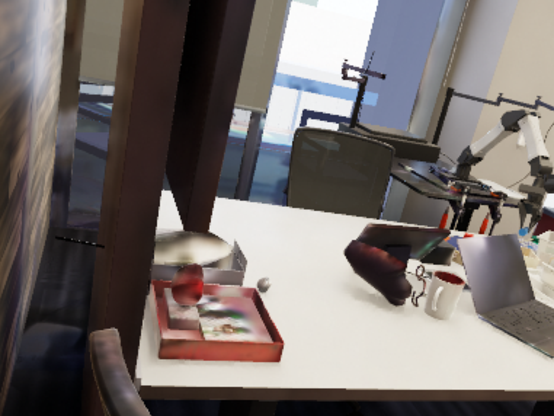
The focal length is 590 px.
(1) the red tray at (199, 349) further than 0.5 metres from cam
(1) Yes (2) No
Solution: 1
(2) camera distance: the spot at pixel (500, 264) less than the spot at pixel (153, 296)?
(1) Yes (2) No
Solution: 2
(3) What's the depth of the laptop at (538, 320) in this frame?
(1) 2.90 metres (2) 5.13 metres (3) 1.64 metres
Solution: 3
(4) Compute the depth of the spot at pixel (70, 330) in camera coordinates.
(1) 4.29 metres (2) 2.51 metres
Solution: 2
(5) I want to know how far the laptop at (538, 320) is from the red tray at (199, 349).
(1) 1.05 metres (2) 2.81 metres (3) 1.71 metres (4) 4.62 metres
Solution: 1
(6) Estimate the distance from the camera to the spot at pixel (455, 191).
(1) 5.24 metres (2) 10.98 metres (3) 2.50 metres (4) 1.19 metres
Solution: 3
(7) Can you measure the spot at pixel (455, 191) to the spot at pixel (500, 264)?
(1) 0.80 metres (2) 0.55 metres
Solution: 1
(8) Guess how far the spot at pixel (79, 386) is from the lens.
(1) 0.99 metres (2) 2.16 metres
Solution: 2
